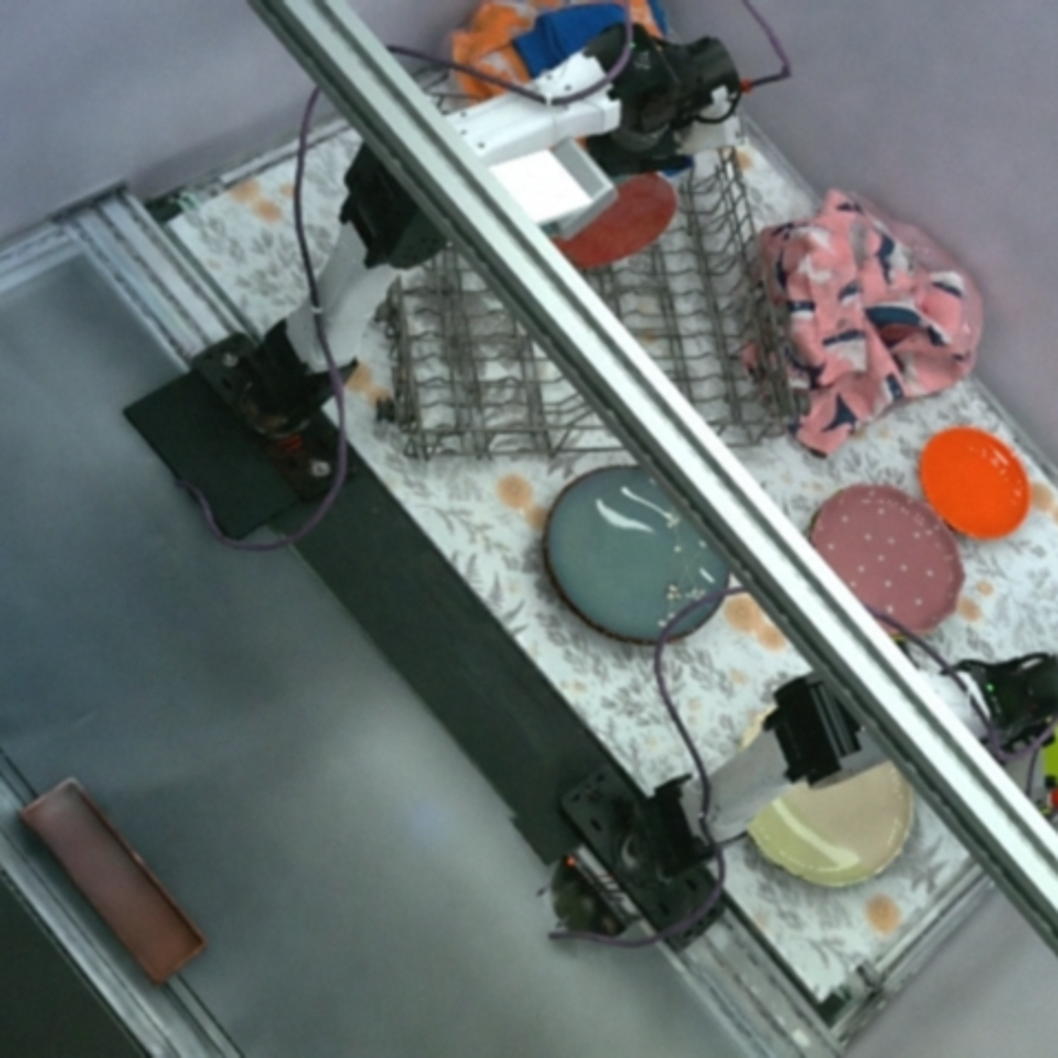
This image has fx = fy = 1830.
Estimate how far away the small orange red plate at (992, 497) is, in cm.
224.3
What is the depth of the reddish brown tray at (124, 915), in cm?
172.3
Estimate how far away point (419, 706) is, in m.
1.887
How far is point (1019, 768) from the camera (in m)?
1.946
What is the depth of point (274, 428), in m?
1.907
